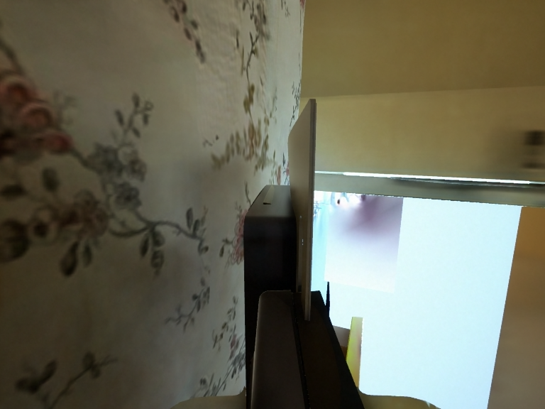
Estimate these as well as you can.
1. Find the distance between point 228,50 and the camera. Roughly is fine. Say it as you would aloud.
Sixteen centimetres.
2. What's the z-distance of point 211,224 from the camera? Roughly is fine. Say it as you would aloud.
Sixteen centimetres.
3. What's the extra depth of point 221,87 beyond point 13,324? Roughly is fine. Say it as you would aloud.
Eight centimetres.
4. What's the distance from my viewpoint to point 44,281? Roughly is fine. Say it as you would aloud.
Eight centimetres.
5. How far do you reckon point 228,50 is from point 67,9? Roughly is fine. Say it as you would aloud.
Nine centimetres.
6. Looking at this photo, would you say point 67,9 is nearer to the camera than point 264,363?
No.
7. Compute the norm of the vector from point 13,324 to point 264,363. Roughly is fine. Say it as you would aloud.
Eight centimetres.
